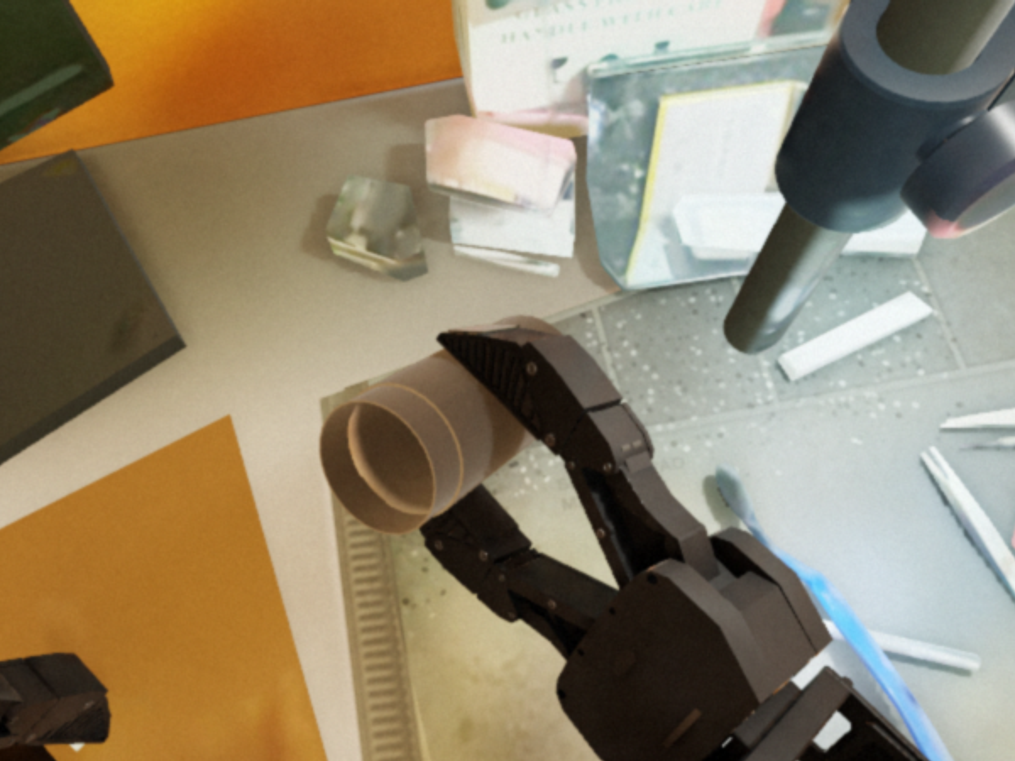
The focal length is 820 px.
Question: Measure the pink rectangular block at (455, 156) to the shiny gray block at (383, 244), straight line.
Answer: The pink rectangular block at (455, 156) and the shiny gray block at (383, 244) sit about 67 millimetres from each other.

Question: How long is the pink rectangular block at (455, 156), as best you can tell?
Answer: The physical length of the pink rectangular block at (455, 156) comes to roughly 86 millimetres.

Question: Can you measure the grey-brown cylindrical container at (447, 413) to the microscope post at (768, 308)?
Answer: The grey-brown cylindrical container at (447, 413) and the microscope post at (768, 308) are 198 millimetres apart.

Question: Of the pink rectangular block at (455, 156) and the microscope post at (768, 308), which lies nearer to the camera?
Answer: Looking at the pink rectangular block at (455, 156) and the microscope post at (768, 308), the camera sits closer to the microscope post.

